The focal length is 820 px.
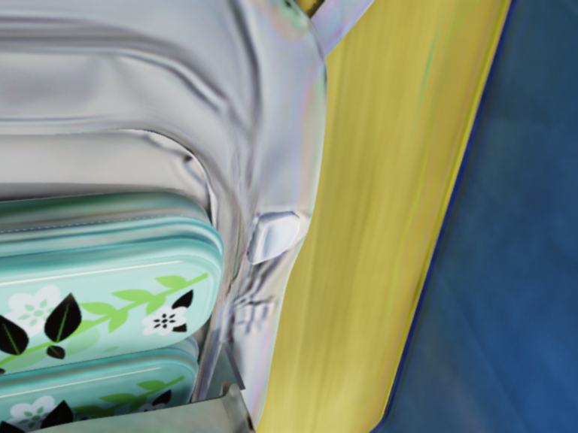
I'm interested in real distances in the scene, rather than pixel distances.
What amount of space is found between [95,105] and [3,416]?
0.159 m

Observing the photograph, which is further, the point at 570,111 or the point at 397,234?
the point at 397,234

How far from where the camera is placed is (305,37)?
0.338 metres

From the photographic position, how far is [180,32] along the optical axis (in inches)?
11.83

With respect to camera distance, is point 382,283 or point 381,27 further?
point 382,283

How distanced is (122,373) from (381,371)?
12.46 inches

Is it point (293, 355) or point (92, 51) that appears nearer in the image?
point (92, 51)

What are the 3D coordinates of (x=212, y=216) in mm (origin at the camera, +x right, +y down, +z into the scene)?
(-35, 0, 375)

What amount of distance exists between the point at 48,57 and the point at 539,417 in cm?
34.2

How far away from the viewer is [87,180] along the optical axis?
348 mm

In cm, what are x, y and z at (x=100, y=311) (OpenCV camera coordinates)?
(-7.9, 4.0, 34.7)

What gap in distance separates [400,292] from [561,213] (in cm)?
17.6

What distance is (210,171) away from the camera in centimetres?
34.8

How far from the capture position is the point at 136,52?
29.8 cm

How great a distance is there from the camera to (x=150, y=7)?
28.9cm

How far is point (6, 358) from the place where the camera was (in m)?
0.348

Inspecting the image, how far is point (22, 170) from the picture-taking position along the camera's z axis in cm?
33.7

